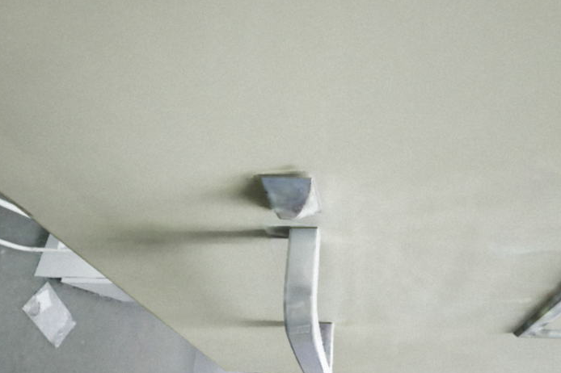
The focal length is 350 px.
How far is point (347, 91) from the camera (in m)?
0.069
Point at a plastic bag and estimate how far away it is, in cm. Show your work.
Position in the image: (50, 324)
Opposite edges: (38, 326), (63, 305)
Apparent size = √((63 - 38)² + (326 - 305)²) = 33 px
True size ≈ 11.7 cm
Distance = focal length · true size / apparent size = 350 · 11.7 / 33 = 124.1 cm
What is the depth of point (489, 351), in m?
0.194
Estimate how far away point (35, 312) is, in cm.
127.0
